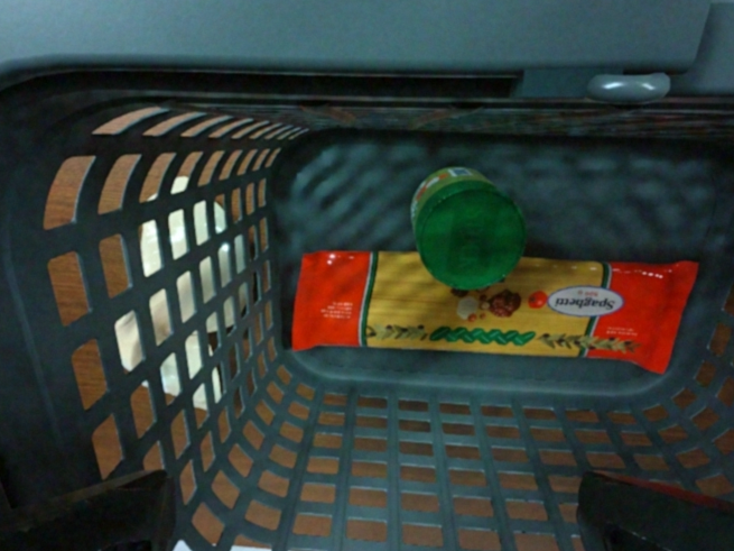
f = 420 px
Q1. Estimate the depth separation of the surface at column 64, row 419 relative to the grey plastic basket located at column 489, row 89. Measure in inches.
A1. 2.5 inches

Q2. Is the small jar located at column 436, row 177 less than 20 inches away from where the picture was taken?
A2. yes

Q3. does the surface at column 49, row 112 sit closer to the lens than the surface at column 333, row 168 does
A3. yes

Q4. In this image, is the surface at column 140, row 75 over 1.4 inches away from the camera?
A4. yes

Q5. Can you tell if the surface at column 445, row 521 is closer to the camera than the surface at column 365, row 95?
A5. no

Q6. How far off is the surface at column 431, row 36 from whoever took this picture? Measure in inches.
A6. 2.8 inches

